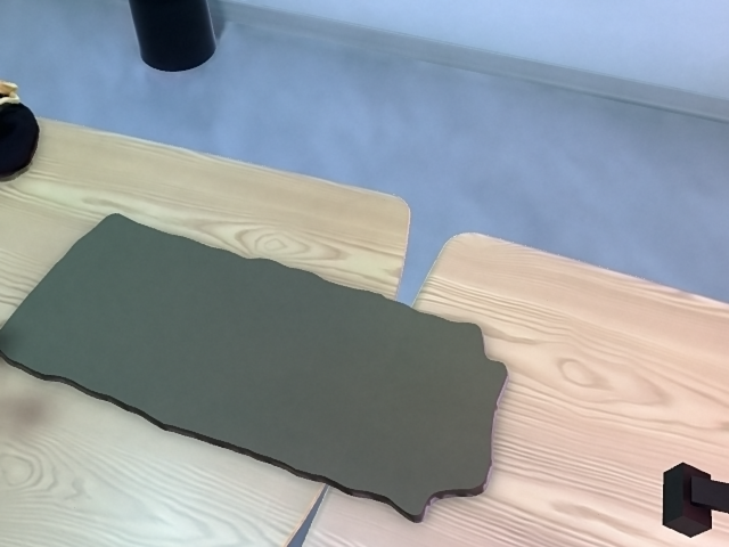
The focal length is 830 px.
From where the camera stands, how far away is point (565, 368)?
903 mm

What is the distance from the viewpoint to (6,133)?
1.137m

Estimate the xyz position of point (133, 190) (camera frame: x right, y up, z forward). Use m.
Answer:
(-0.306, 0.110, 1.099)

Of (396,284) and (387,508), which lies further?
(396,284)

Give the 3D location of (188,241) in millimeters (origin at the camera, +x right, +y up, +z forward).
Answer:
(-218, 40, 1024)

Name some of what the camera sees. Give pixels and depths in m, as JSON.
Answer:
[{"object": "dark olive slab", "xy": [351, 406], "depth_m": 0.871}]

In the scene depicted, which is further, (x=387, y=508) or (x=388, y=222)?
(x=388, y=222)

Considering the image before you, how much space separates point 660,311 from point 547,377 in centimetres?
16.5

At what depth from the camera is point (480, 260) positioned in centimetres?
101.2

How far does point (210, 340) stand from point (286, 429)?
0.146 m

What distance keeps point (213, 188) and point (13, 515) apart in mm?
477

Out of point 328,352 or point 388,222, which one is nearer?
point 328,352

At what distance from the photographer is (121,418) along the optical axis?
0.877 m

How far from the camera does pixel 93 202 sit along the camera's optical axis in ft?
3.562

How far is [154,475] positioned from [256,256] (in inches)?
11.92

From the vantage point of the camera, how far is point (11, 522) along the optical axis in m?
0.804

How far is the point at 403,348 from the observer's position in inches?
36.12

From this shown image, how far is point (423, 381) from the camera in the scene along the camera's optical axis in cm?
88.8
